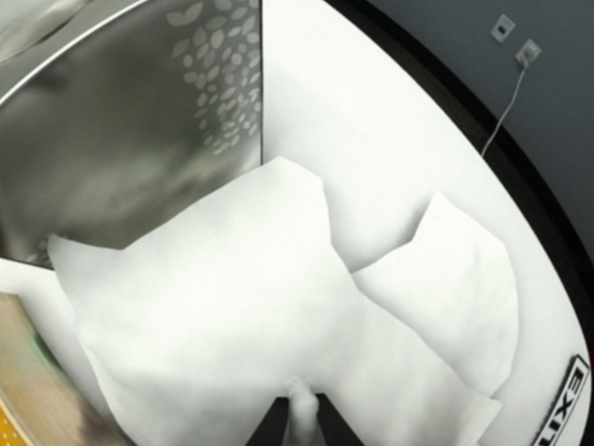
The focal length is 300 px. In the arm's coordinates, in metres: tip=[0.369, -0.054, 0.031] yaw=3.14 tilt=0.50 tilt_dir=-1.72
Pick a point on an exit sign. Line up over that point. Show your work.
Exit sign: at (577, 368)
Going straight down, the gripper lands at: (291, 379)
Offset right in the image ≈ 0.242 m
Offset up in the image ≈ -0.049 m (as if seen from straight overhead; perspective puts the point's pixel above the landing spot)
Image right, in the arm's axes = (cos(yaw), sin(yaw)) = (cos(3.14), sin(3.14)) = (-1.000, 0.002)
Image up, in the arm's axes = (-sin(yaw), cos(yaw)) = (-0.002, -1.000)
Move = offset right × image right + offset up × image up = 0.242 × (-1.000, 0.002) + (-0.049) × (-0.002, -1.000) = (-0.242, 0.049) m
Target = tip + move = (0.369, -0.054) + (-0.242, 0.049) = (0.127, -0.005) m
Distance to move = √((-0.242)² + 0.049²) = 0.247 m
Lined up before the move (within 0.02 m)? 0.247 ≥ 0.02, so no
